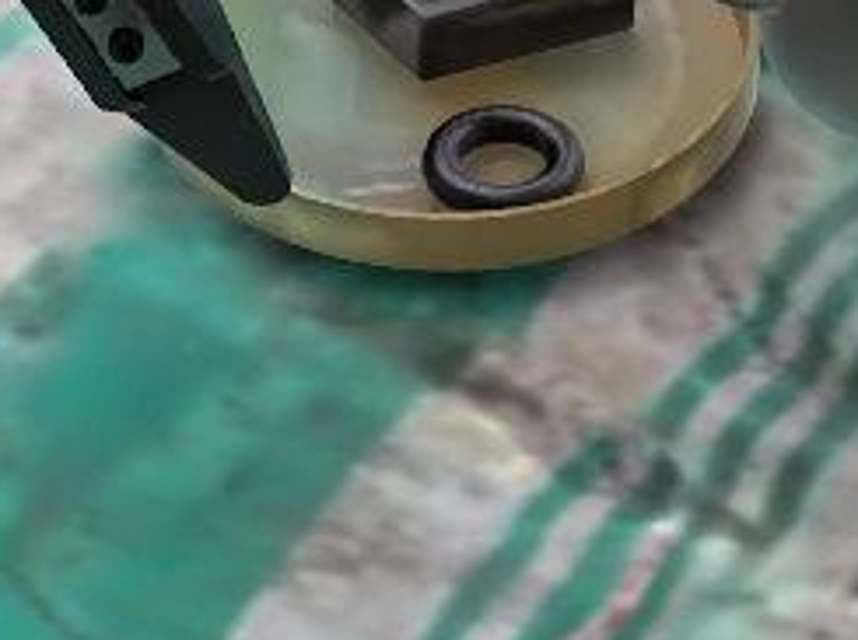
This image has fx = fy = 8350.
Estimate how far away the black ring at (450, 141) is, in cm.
144.3
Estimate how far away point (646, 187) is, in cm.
144.7
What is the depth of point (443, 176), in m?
1.453
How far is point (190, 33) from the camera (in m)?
1.205
